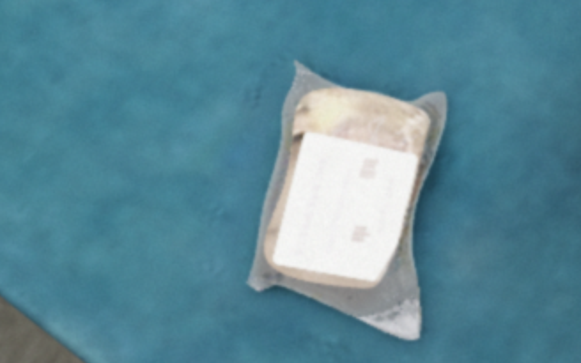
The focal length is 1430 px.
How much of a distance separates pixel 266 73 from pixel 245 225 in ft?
0.312

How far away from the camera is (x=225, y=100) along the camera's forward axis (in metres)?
0.883

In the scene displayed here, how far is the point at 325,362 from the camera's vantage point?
2.810 ft

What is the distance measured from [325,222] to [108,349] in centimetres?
15.5

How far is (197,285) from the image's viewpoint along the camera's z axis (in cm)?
86.9

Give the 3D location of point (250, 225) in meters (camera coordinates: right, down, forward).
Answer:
(-0.024, 0.027, 0.871)

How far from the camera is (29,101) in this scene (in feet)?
2.928

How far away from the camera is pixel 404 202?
2.722ft

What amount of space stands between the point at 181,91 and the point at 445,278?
19.9 centimetres

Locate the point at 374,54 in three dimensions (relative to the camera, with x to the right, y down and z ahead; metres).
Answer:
(0.052, -0.078, 0.880)

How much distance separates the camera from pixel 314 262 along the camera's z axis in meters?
0.829

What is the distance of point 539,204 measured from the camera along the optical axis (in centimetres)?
86.0

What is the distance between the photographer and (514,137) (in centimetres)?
86.7
